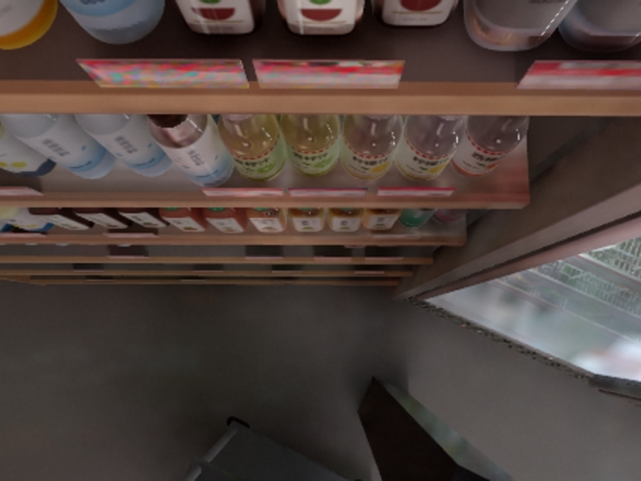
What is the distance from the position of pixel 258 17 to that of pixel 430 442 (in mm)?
736

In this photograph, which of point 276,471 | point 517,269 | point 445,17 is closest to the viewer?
point 445,17

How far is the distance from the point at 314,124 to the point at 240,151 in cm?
8.5

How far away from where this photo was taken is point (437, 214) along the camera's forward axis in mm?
931

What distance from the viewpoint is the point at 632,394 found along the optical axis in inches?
56.32

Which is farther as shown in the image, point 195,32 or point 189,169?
point 189,169

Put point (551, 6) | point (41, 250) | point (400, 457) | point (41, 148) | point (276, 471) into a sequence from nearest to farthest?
point (551, 6)
point (41, 148)
point (400, 457)
point (41, 250)
point (276, 471)

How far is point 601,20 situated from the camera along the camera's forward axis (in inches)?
12.95

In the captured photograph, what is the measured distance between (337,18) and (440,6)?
0.066 meters

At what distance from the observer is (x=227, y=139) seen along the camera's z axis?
0.551 meters

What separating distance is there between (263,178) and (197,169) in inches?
3.39

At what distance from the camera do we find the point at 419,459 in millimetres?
889

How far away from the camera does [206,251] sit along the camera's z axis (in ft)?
4.234

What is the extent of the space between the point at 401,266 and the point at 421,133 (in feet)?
3.528

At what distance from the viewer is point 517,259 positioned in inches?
31.28

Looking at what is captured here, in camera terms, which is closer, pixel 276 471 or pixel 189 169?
pixel 189 169

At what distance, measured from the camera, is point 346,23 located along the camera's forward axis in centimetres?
34.9

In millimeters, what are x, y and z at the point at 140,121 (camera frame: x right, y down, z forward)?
(-184, -122, 554)

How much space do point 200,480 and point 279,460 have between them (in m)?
0.556

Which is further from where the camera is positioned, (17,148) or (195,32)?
(17,148)

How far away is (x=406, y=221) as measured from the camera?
0.930 m

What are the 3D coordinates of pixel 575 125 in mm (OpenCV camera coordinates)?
(259, -117, 544)

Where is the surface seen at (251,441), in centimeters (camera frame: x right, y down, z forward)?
(-23.4, 68.1, 183.7)
